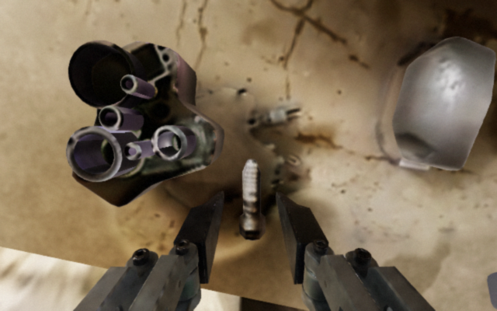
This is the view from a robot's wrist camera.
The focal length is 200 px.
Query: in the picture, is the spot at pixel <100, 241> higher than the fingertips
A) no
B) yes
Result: A
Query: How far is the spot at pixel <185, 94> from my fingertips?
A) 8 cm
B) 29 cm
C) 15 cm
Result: A
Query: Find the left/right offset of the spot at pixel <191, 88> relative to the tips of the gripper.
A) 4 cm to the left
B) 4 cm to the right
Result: A
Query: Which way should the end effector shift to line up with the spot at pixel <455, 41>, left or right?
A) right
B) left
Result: A
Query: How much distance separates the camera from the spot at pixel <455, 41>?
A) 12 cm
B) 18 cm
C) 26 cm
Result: A
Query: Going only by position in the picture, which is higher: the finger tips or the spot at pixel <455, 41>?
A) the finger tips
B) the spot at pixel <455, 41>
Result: B
